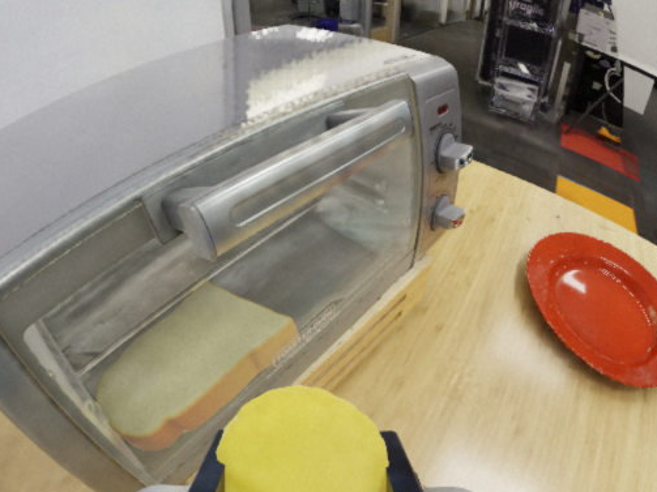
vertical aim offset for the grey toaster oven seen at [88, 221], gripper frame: up: 72 mm
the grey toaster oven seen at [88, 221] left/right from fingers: left: 84 mm
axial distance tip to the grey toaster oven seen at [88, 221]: 37 mm
